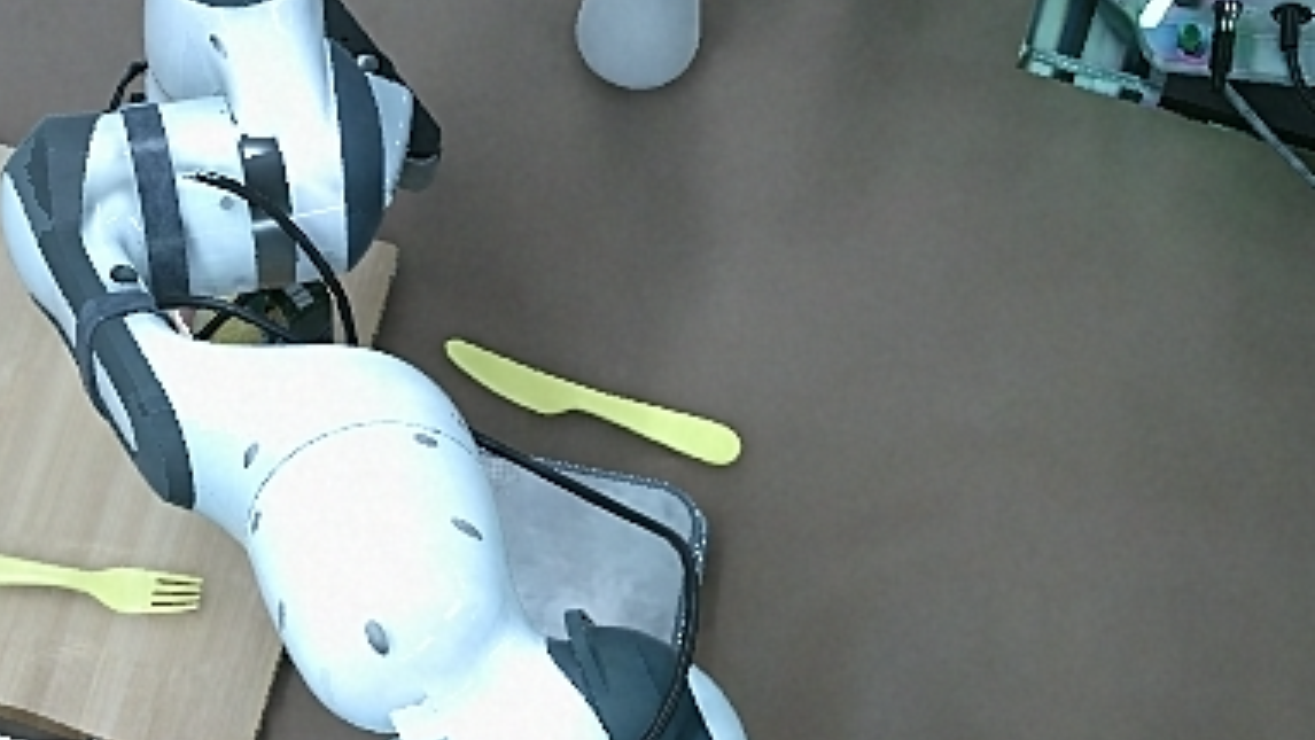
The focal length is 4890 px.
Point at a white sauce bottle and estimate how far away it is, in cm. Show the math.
Location: (621, 22)
Edge pixels: (582, 9), (698, 13)
Size in pixels = sqrt((698 - 582)^2 + (13 - 9)^2) = 116 px
Real size: about 6.6 cm
Depth = focal length * real size / size in pixels = 4890 * 6.6 / 116 = 278.2 cm
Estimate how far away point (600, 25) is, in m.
2.769
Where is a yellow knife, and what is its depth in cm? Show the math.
Location: (487, 363)
Edge pixels: (454, 362), (739, 453)
Size in pixels = sqrt((739 - 454)^2 + (453 - 362)^2) = 299 px
Real size: about 16.5 cm
Depth = focal length * real size / size in pixels = 4890 * 16.5 / 299 = 269.8 cm
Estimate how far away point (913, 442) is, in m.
2.711
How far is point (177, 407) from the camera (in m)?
2.171
